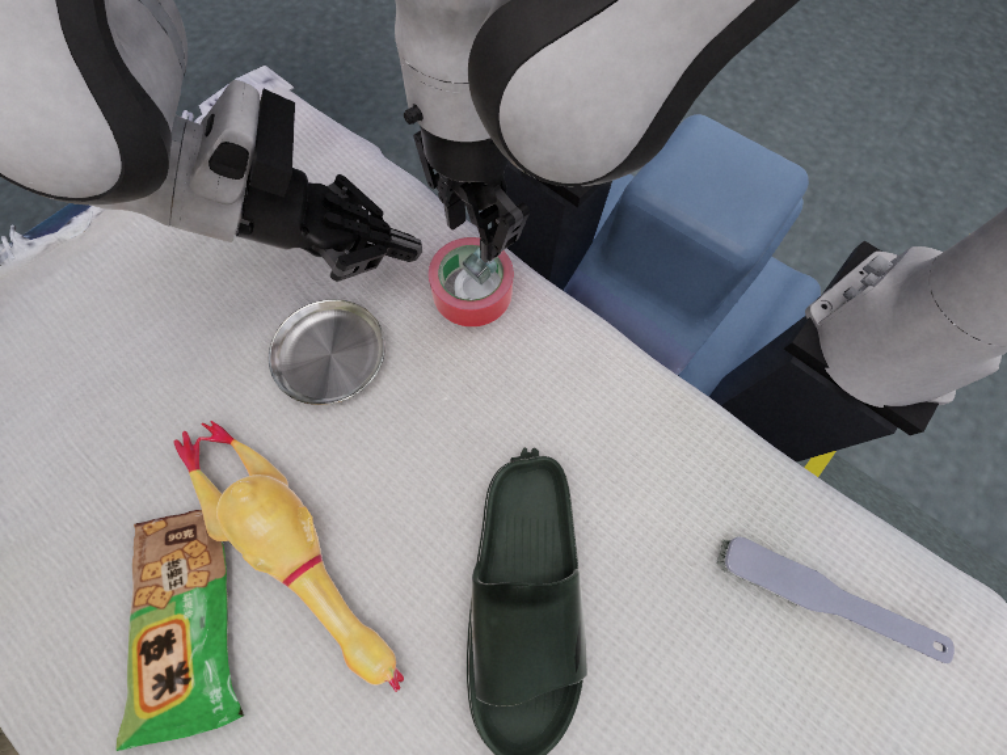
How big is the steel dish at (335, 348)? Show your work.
True span ≈ 13.7 cm
Edge pixels: (269, 351), (385, 351)
Span in the image = 385 - 269 = 116 px
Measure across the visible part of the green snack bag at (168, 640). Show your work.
True span ≈ 20.3 cm
Edge pixels: (155, 519), (180, 737)
Span in the image = sqrt((180 - 155)^2 + (737 - 519)^2) = 219 px
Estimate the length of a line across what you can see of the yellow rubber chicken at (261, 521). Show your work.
True span ≈ 31.2 cm
Edge pixels: (183, 443), (394, 654)
Span in the image = sqrt((394 - 183)^2 + (654 - 443)^2) = 298 px
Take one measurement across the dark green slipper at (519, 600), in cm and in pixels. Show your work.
True span ≈ 10.4 cm
Edge pixels: (471, 600), (581, 600)
Span in the image = 581 - 471 = 110 px
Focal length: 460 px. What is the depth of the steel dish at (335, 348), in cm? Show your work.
Distance = focal length * true span / span in the image = 460 * 13.7 / 116 = 54.3 cm
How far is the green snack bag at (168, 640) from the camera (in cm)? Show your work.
Distance = focal length * true span / span in the image = 460 * 20.3 / 219 = 42.6 cm
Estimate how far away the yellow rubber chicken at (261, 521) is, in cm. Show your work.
Distance = focal length * true span / span in the image = 460 * 31.2 / 298 = 48.2 cm
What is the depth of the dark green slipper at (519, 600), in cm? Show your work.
Distance = focal length * true span / span in the image = 460 * 10.4 / 110 = 43.5 cm
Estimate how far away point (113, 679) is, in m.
0.442
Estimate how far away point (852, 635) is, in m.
0.473
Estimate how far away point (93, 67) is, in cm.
22.5
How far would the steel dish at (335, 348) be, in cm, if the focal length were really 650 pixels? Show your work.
Distance = focal length * true span / span in the image = 650 * 13.7 / 116 = 76.8 cm
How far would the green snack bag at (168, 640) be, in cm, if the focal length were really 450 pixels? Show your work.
Distance = focal length * true span / span in the image = 450 * 20.3 / 219 = 41.7 cm
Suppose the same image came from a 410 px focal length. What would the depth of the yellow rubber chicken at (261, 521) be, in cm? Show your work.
Distance = focal length * true span / span in the image = 410 * 31.2 / 298 = 42.9 cm
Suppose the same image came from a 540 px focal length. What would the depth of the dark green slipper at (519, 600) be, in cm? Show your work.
Distance = focal length * true span / span in the image = 540 * 10.4 / 110 = 51.1 cm
